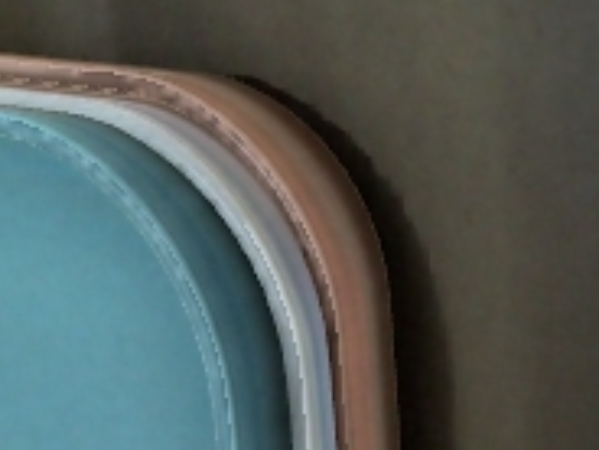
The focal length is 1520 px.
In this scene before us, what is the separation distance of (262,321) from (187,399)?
0.022 metres

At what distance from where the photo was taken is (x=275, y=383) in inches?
6.56

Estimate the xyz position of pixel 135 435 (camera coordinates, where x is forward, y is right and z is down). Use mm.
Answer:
(189, -20, 26)

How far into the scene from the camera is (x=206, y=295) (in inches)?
6.16

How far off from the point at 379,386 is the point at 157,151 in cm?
3.9

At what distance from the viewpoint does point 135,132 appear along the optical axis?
16.9 centimetres

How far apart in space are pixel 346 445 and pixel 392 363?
15 mm

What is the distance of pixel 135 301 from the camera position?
0.183m

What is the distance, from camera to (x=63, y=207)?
18.5cm

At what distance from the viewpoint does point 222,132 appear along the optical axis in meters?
0.172

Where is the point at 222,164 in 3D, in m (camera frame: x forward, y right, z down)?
(0.169, -0.008, -0.007)

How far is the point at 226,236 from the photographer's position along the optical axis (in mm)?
165

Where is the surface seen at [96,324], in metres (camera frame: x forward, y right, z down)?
(0.188, -0.025, 0.012)

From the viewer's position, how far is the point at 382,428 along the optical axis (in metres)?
0.183

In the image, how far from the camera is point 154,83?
0.578ft

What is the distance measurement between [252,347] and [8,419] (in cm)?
5.3

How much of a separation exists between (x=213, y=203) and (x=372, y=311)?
1.01 inches
